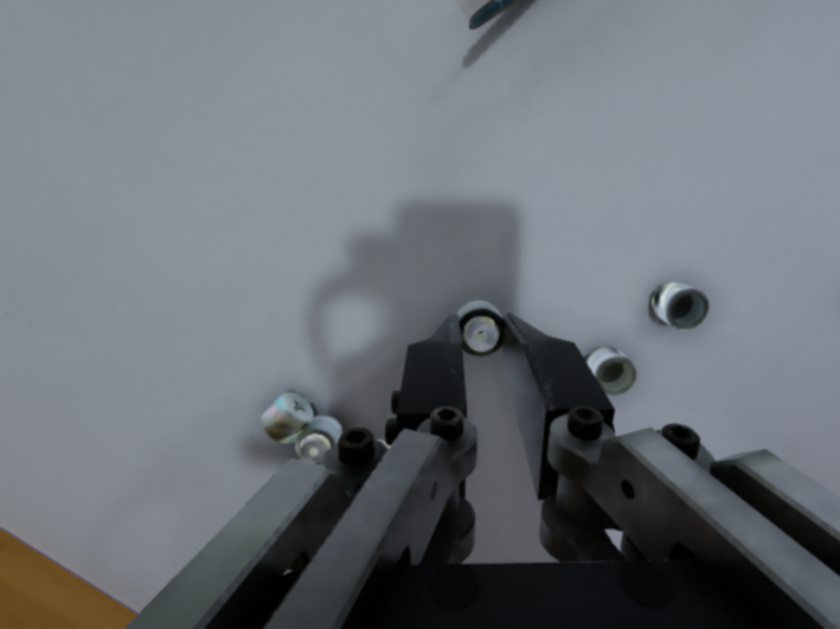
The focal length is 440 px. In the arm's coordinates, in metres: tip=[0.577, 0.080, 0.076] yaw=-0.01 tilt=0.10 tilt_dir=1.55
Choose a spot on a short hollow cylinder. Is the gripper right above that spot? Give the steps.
Short hollow cylinder: at (688, 310)
Where the gripper would land: (474, 303)
Gap right in the picture ~ 0.076 m
Gap up in the picture ~ 0.000 m
Picture right, in the arm's axes = (cos(yaw), sin(yaw)) = (cos(-0.01), sin(-0.01)) = (1.000, -0.010)
Picture up, in the arm's axes = (-sin(yaw), cos(yaw)) = (0.010, 1.000)
Move = gap right * picture right + gap up * picture up = 0.076 * (1.000, -0.010) + 0.000 * (0.010, 1.000) = (0.076, -0.001) m
Target = tip + move = (0.577, 0.080) + (0.076, -0.001) = (0.653, 0.079) m
Distance to move = sqrt(0.076**2 + (-0.001)**2) = 0.076 m
Lined up (within 0.02 m)? 0.076 >= 0.02, so no
